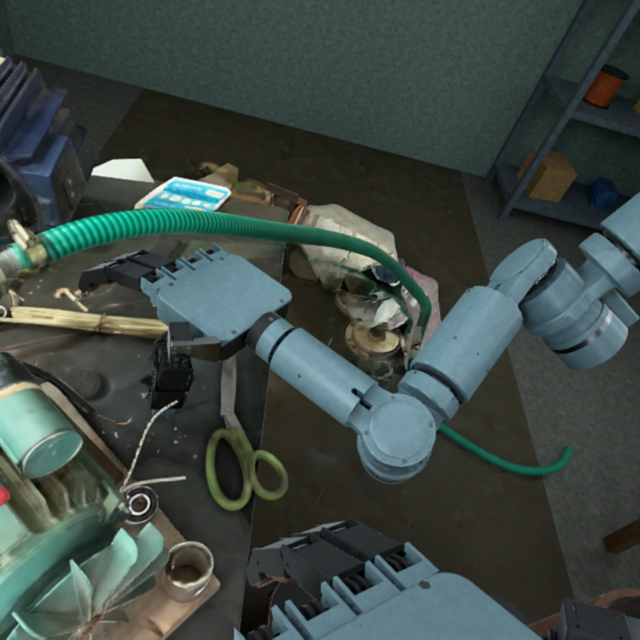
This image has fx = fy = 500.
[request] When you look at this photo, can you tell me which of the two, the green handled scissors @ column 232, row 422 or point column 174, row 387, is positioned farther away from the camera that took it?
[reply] The green handled scissors @ column 232, row 422.
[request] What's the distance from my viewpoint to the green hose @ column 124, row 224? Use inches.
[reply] About 17.7 in.
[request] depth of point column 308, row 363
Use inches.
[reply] About 17.2 in.
